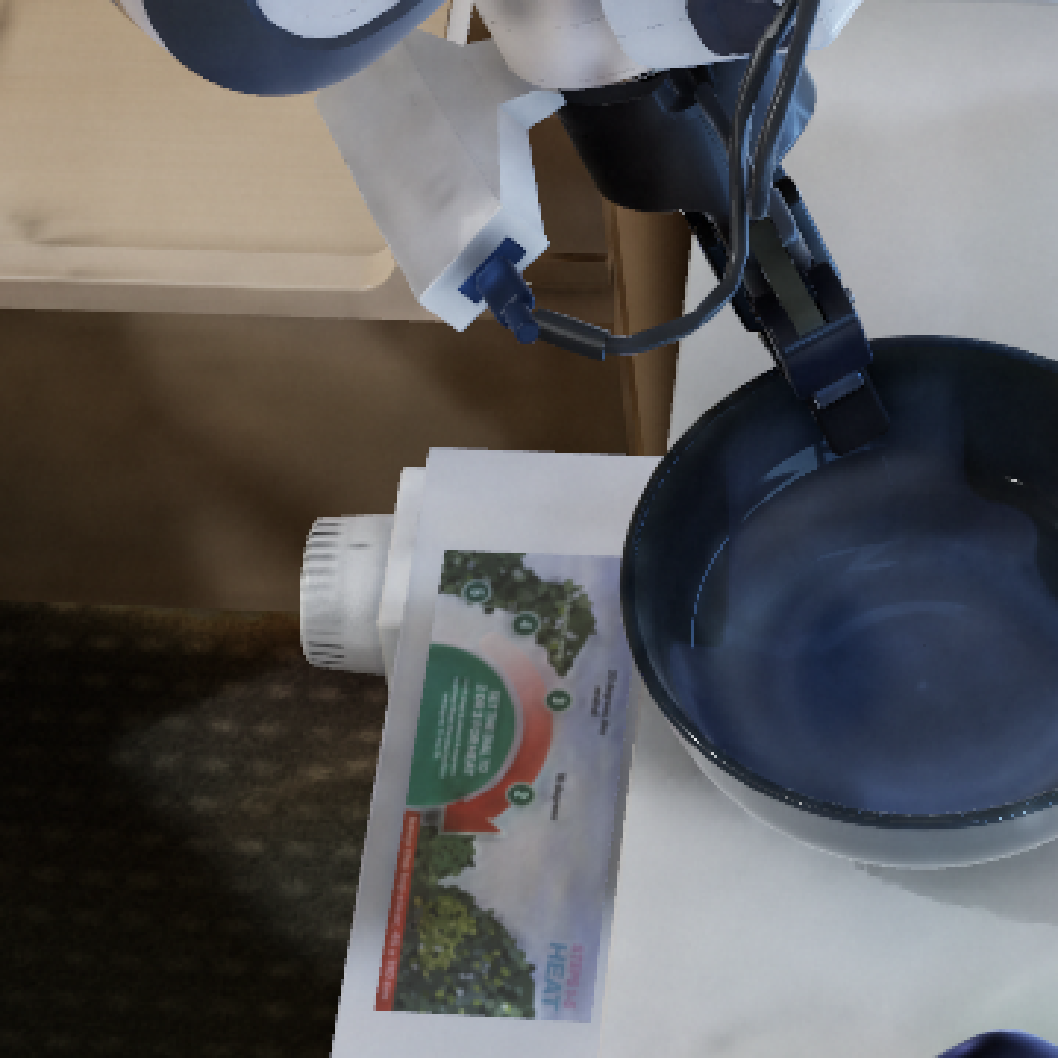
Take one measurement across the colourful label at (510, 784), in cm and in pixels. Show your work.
Actual size ≈ 7.7 cm
Endpoints: (411, 773), (616, 797)
Apparent size = sqrt((616 - 411)^2 + (797 - 773)^2) = 206 px
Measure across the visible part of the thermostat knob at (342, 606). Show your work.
Actual size ≈ 6.0 cm
Endpoints: (339, 669), (348, 517)
Apparent size = sqrt((348 - 339)^2 + (669 - 517)^2) = 152 px
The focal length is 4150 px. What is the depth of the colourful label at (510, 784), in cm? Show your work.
Depth = focal length * actual size / apparent size = 4150 * 7.7 / 206 = 155.1 cm
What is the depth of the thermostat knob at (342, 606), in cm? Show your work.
Depth = focal length * actual size / apparent size = 4150 * 6.0 / 152 = 163.8 cm
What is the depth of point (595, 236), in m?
1.966
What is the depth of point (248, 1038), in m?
2.164
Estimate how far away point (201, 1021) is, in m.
2.172
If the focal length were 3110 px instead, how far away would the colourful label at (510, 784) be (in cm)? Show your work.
Depth = focal length * actual size / apparent size = 3110 * 7.7 / 206 = 116.2 cm
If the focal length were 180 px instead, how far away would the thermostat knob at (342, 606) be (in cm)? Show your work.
Depth = focal length * actual size / apparent size = 180 * 6.0 / 152 = 7.1 cm
